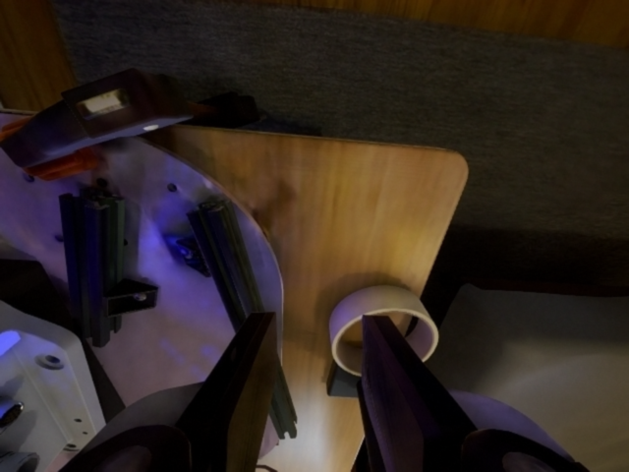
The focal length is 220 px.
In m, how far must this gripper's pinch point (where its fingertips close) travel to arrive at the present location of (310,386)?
0.225

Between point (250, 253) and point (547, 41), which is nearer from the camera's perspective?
point (250, 253)

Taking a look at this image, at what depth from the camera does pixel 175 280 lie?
163 mm

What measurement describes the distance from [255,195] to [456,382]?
1.094 meters

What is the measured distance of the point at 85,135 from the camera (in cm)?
8.7

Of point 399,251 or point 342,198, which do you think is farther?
point 399,251

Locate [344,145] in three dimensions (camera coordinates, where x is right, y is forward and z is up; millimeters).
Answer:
(18, 129, 54)

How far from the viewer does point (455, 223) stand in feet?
3.384

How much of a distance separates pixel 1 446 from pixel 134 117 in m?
0.227

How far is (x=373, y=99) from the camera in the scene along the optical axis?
31.21 inches

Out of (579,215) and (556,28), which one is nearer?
(556,28)

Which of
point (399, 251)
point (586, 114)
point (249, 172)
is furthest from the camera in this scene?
point (586, 114)

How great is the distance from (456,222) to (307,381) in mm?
1063

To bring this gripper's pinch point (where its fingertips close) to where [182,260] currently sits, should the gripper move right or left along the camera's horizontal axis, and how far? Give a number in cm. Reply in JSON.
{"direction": "left", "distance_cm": 9.5}

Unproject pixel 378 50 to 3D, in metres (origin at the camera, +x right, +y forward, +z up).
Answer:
(0.214, 0.728, 0.617)

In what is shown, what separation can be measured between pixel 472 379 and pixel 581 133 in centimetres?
103.9

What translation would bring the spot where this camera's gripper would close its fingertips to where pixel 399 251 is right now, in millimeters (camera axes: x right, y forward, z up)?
(63, 99, 21)

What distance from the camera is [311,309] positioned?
189 mm

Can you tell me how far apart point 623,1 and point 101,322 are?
58.45 inches

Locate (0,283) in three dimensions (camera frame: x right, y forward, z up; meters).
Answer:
(-0.188, 0.131, -0.029)

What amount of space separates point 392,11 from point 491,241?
1044 mm

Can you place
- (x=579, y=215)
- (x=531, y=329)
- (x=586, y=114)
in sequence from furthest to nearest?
(x=579, y=215) > (x=586, y=114) > (x=531, y=329)

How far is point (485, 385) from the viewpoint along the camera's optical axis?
0.733 m

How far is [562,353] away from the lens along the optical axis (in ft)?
2.093

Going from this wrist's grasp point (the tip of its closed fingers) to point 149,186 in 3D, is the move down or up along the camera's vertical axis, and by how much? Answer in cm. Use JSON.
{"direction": "up", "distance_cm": 6.2}

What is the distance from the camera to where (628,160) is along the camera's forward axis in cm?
91.6

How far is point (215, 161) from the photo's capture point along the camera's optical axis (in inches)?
5.18
